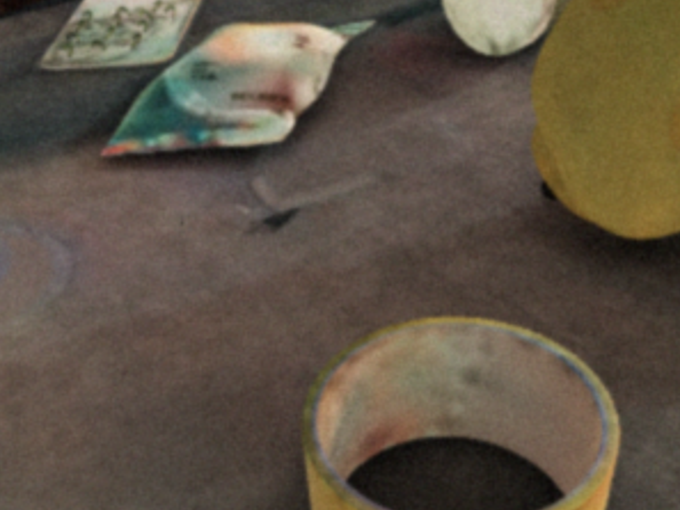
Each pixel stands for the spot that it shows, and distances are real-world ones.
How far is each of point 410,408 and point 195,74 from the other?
0.28 m

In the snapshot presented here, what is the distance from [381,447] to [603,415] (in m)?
0.08

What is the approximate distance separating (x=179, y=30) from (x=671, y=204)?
0.41m

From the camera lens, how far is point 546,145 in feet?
1.23

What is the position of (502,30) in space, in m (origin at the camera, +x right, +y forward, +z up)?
(0.095, 0.546, 0.131)

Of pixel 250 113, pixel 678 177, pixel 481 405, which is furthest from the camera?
pixel 250 113

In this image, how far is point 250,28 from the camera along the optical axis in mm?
558

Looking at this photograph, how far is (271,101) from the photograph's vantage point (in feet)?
1.62

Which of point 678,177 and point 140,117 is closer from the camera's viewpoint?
point 678,177

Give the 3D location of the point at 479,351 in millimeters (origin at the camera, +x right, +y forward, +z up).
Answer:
(43, 276, -31)

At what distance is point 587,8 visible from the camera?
1.126 feet

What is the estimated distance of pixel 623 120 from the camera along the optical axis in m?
0.32

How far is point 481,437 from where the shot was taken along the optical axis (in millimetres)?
297

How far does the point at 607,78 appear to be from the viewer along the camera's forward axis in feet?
1.08

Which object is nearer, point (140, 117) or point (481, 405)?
point (481, 405)

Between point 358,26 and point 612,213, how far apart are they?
0.32 metres

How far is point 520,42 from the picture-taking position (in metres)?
0.54
